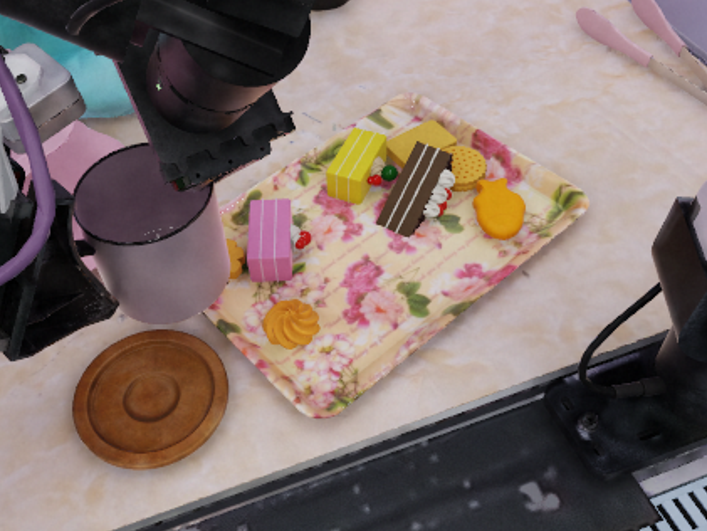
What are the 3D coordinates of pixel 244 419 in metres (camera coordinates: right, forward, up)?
(-0.077, 0.544, -0.108)

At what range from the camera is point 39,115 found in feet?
1.157

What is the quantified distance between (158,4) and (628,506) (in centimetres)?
40.8

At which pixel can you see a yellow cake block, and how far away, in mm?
(345, 170), 657 mm

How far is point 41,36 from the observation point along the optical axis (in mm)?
711

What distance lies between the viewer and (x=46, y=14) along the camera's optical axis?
301 millimetres

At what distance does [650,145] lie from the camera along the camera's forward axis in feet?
2.350

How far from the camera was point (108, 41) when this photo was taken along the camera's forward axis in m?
0.311

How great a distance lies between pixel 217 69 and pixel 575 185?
422mm

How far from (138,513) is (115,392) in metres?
0.091

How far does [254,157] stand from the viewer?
432mm

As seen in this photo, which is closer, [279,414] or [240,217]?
[279,414]

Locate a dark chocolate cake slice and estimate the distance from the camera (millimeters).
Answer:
(407, 214), 651 millimeters

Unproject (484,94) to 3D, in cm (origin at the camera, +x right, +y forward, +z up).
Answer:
(12.5, 76.8, 16.5)

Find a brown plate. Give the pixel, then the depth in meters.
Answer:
[172,385], 0.555 meters

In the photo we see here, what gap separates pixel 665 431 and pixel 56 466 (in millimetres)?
403

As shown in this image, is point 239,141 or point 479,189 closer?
point 239,141

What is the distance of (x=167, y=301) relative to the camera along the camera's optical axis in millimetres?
496

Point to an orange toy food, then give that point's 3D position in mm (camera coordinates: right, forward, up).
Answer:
[491, 204], at (111, 650, 50)

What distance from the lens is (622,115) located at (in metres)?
0.743

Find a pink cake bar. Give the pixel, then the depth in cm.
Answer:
(277, 237), 61.0 cm

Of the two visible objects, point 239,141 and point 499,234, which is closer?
point 239,141
